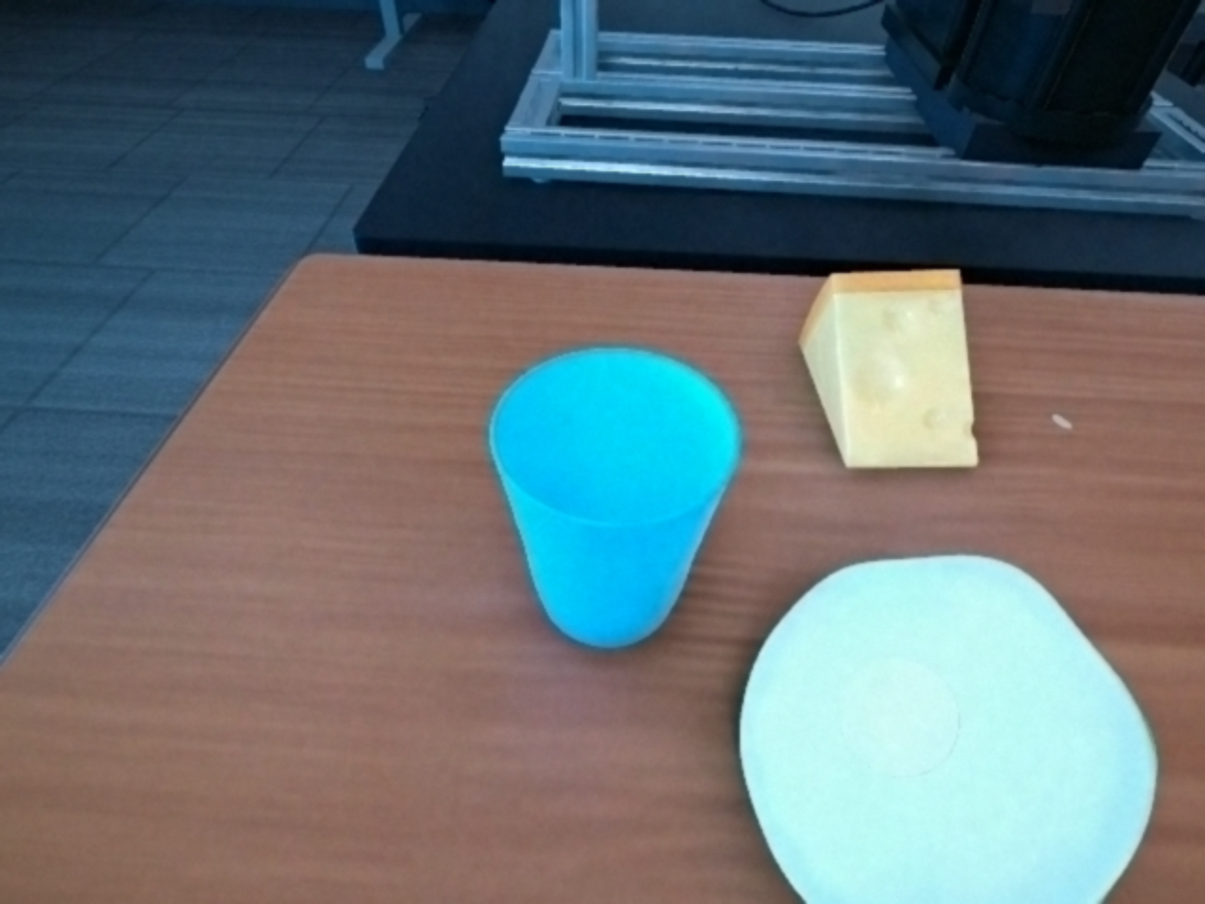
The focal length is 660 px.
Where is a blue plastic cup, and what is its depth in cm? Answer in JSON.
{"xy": [607, 452], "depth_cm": 14.5}
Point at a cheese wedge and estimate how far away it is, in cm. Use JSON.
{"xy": [878, 349], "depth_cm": 18.6}
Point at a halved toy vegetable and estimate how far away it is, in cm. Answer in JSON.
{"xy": [932, 741], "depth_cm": 9.7}
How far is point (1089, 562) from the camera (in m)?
0.163
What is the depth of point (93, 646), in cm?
14.2
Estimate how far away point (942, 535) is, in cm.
16.7
